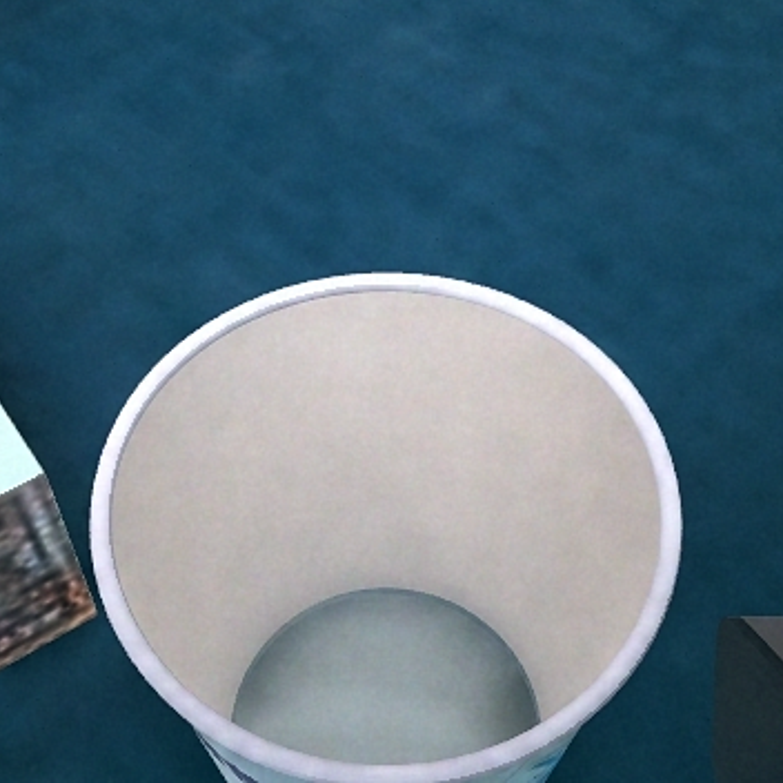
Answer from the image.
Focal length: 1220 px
Is the spot at pixel (663, 25) left or right of the gripper, and by how much?
A: right 0.08 metres B: left 0.08 metres
Answer: A
Estimate the distance between the fingertips and the spot at pixel (121, 72).
A: 0.12 metres B: 0.23 metres C: 0.06 metres D: 0.44 metres
Answer: B
vertical distance from gripper axis to the spot at pixel (663, 25) (tool frame)?
A: down 0.11 metres B: up 0.11 metres
Answer: B
Give the along-axis distance from the fingertip plane to the spot at pixel (663, 25).
A: 0.21 metres B: 0.11 metres
Answer: A
